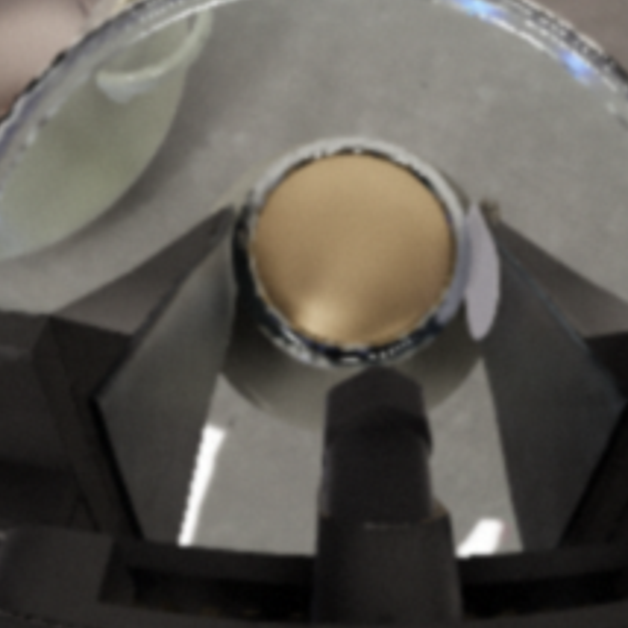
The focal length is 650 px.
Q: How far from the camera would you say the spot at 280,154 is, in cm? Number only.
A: 14.9
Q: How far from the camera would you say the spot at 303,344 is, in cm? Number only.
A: 11.4
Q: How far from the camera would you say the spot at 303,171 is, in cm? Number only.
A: 12.0
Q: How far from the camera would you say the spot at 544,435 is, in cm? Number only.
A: 9.0
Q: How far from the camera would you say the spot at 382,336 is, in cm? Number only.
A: 11.5
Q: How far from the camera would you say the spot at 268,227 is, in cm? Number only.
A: 11.8
